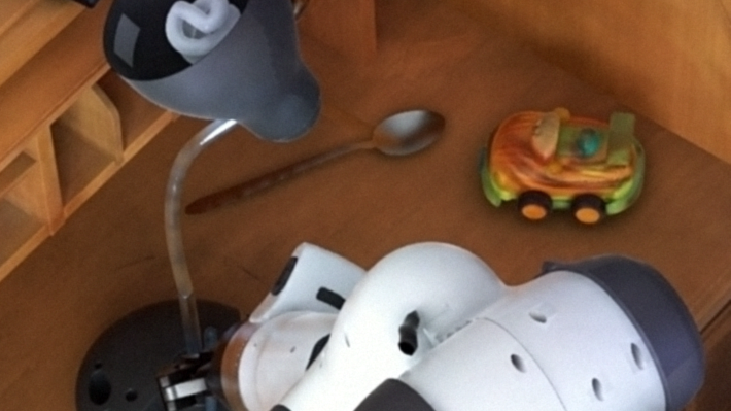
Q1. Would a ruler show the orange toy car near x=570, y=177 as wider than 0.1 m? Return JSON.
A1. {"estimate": false}

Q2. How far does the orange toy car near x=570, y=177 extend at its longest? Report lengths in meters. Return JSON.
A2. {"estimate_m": 0.13}

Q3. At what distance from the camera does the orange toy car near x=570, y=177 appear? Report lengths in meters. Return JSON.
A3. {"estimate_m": 3.10}

